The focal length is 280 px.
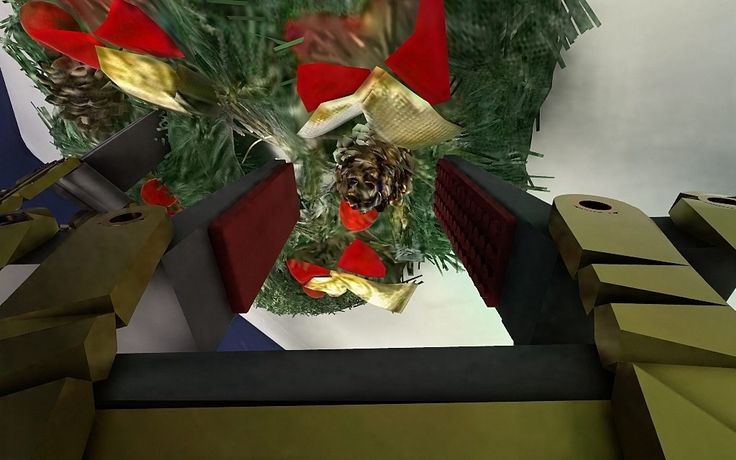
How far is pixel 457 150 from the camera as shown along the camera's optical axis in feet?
0.411

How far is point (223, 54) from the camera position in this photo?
124 mm

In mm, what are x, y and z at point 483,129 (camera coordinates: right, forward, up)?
(47, 115, 41)

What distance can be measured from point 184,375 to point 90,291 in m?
0.013

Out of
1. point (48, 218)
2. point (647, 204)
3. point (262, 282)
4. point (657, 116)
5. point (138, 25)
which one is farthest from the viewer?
point (647, 204)

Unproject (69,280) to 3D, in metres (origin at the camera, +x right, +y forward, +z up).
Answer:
(-0.030, 0.028, -0.005)

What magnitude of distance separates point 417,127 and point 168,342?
0.302ft

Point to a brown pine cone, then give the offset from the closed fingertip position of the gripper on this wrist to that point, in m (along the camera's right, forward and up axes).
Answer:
[369,184], offset (0.002, 0.005, 0.002)

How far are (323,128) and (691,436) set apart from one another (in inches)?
5.13

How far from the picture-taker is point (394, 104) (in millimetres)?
94

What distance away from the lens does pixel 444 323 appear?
0.284m

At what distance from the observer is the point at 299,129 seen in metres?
0.138

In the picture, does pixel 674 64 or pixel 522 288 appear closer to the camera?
pixel 522 288

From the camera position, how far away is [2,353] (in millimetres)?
20

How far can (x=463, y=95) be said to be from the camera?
105 mm

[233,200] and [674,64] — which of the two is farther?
[674,64]

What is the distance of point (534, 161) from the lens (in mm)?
166

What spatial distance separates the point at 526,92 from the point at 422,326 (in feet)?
0.840
